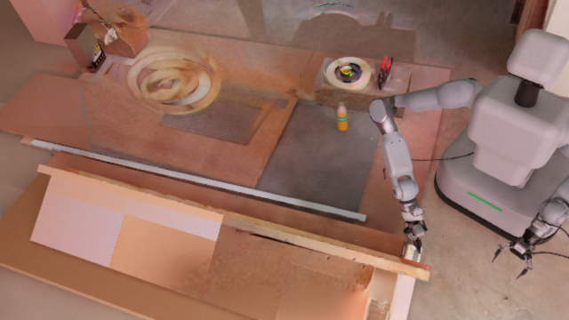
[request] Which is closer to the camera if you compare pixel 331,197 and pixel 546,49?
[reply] Looks like pixel 546,49.
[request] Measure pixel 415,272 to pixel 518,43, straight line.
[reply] About 0.90 m, straight-line.
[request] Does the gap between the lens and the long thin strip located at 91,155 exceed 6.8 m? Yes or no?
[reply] No
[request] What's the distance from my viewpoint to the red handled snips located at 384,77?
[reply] The depth is 2.64 m.
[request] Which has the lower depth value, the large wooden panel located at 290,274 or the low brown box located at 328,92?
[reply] The large wooden panel is nearer.
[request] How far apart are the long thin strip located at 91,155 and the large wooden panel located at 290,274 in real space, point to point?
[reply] roughly 1.52 m
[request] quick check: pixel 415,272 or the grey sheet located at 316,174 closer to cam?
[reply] Pixel 415,272 is the nearer one.
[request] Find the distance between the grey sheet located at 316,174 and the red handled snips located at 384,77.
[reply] About 0.68 m.
